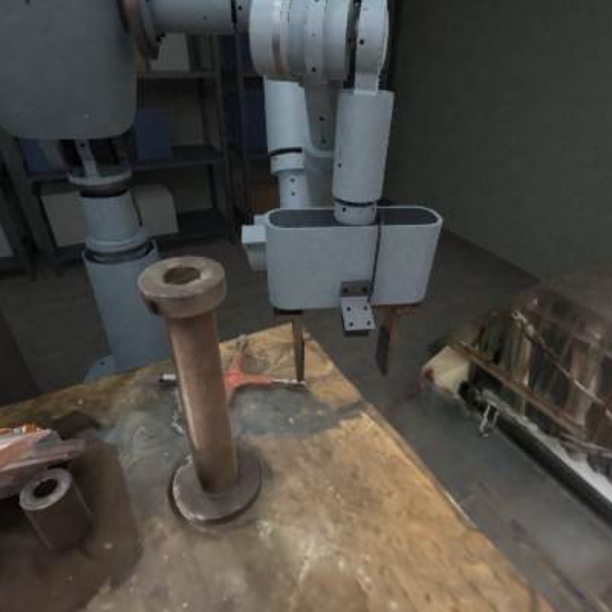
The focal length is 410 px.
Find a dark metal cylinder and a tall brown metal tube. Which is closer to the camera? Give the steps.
Dark metal cylinder: pixel (66, 527), depth ≈ 38.0 cm
Tall brown metal tube: pixel (230, 485), depth ≈ 44.1 cm
Comparison: 38.0 < 44.1
Closer to the camera: dark metal cylinder
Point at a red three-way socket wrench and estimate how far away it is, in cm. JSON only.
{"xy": [230, 377], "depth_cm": 58.0}
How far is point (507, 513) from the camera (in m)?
1.341
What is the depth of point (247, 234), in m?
0.589
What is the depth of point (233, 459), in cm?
43.1
